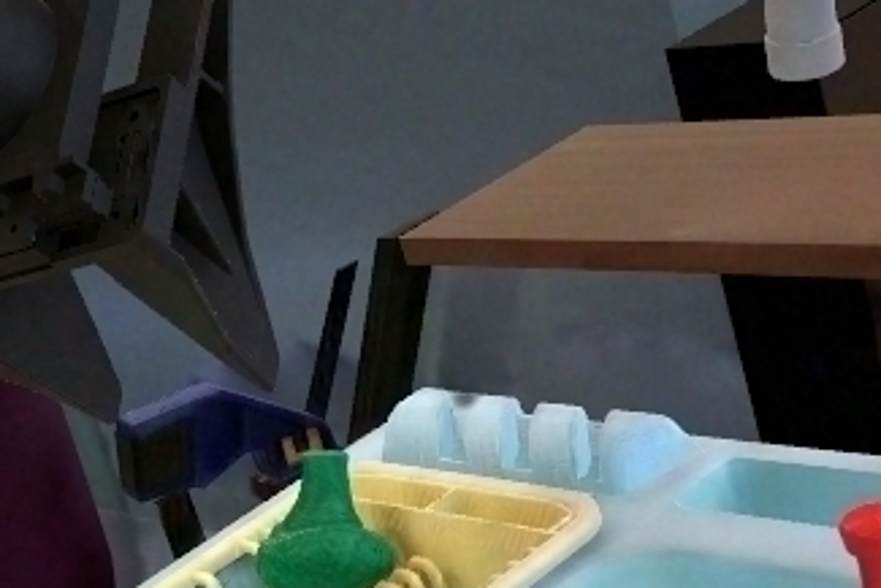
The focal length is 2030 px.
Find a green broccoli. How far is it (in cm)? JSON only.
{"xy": [351, 564], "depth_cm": 66.6}
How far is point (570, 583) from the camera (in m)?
0.625
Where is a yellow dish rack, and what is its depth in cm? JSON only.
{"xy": [456, 540], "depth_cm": 67.8}
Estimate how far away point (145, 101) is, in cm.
53.0
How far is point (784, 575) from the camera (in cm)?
59.3
